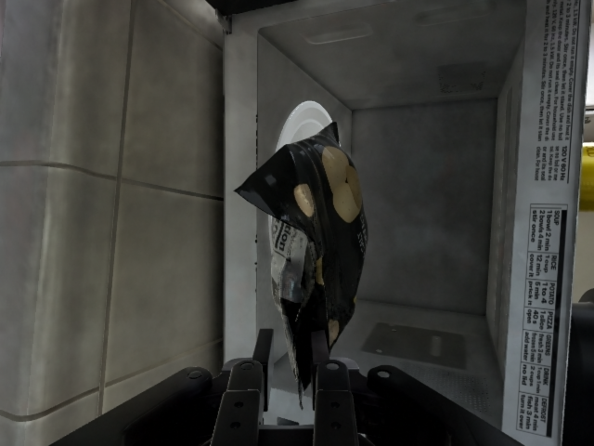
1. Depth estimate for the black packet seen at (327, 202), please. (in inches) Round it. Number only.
8
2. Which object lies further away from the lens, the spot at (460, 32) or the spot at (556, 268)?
spot at (460, 32)
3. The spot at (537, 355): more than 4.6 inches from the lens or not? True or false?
true
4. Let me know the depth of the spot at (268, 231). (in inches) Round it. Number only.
15
